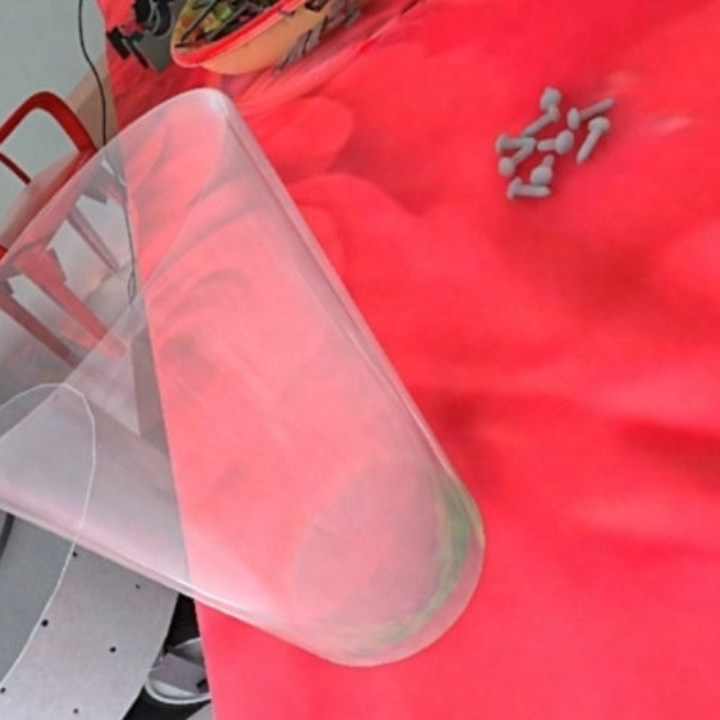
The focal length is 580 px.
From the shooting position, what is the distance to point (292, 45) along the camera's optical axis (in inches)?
12.97

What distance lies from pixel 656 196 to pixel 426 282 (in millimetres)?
51

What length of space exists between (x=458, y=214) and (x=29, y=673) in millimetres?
496

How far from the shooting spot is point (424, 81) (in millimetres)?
244

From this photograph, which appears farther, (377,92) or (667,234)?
(377,92)

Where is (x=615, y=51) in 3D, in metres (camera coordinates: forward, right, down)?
(0.193, 0.061, -0.071)

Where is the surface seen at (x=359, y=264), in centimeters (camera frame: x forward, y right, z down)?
(19.3, -0.4, -2.3)

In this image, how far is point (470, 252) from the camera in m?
0.169

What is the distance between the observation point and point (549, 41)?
8.44 inches

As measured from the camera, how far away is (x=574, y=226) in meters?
0.156

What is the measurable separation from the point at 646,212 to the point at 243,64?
0.261 meters

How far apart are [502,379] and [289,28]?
246mm

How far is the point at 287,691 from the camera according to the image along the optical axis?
10.4 cm

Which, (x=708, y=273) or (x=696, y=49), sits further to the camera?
(x=696, y=49)

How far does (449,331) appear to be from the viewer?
0.153 meters

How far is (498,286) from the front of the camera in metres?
0.155
